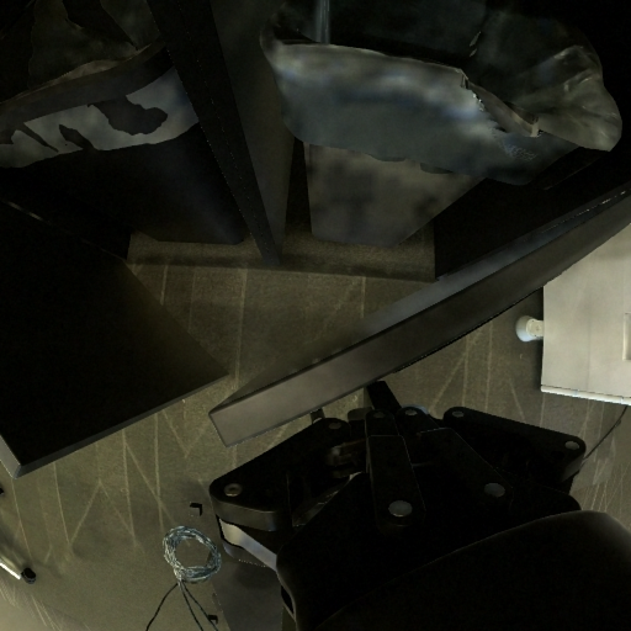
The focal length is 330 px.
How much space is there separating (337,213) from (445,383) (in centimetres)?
53.6

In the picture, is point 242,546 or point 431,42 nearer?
point 242,546

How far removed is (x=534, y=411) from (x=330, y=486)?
1018mm

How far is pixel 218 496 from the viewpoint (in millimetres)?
76

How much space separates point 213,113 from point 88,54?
45.4 cm

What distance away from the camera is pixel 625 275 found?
1.623ft

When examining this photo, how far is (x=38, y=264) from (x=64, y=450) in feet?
1.06

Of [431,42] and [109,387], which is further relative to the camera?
[431,42]

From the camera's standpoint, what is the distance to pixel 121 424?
28.3 centimetres

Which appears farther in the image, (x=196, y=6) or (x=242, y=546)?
(x=196, y=6)

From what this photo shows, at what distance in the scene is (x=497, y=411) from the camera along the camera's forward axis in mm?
828

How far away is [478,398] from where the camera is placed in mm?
829

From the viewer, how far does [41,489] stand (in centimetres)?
74.2

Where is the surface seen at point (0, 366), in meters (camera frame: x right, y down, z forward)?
(-0.257, 0.042, 0.176)

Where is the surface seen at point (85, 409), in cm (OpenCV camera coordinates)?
(-21.4, 8.8, 24.3)

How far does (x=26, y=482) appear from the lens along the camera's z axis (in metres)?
0.74

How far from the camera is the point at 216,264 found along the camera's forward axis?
2.743ft

